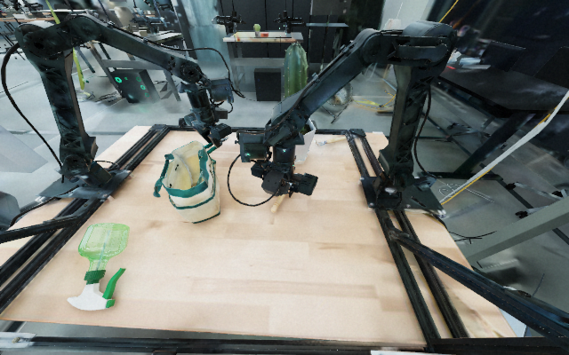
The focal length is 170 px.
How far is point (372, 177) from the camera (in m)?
0.586
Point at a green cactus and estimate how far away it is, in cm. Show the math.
Pixel: (293, 73)
Opposite edges: (284, 70), (306, 71)
Size in the image = sqrt((306 - 284)^2 + (71 - 70)^2) = 22 px
True size ≈ 6.1 cm
Distance = focal length * true size / size in the image = 170 * 6.1 / 22 = 47.1 cm
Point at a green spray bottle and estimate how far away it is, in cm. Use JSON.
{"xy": [91, 248], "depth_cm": 36.9}
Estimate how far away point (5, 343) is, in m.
0.307
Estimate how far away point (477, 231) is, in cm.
140.2
